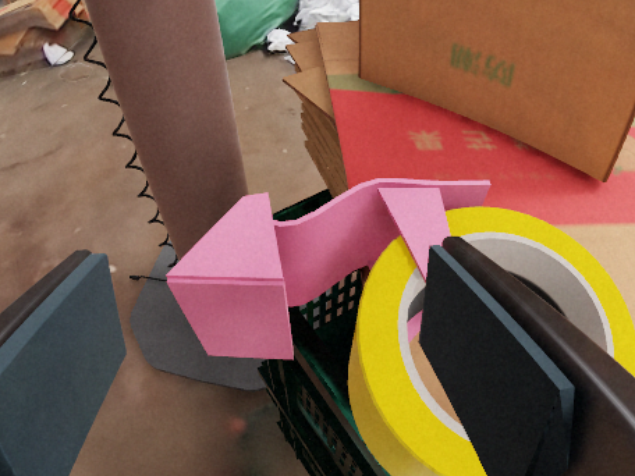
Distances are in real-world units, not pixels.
I'm wondering how far point <170, 210> is from point <586, 124>. Answer in a sentence.
Answer:
Measured in 3D, the distance from point <586, 124> to point <170, 210> is 66 cm.
Depth reading at point <600, 308>? Answer in a sentence.
Answer:
Seen from the camera, point <600, 308> lies at a depth of 14 cm.
Depth check: which is nearer the camera, point <188, 370> or point <135, 277>? Answer in a sentence.
Answer:
Weighing point <188, 370> against point <135, 277> for camera distance, the nearer is point <188, 370>.
In this image, is point <170, 210> over 130 cm away from the camera? Answer yes or no.
Answer:
no
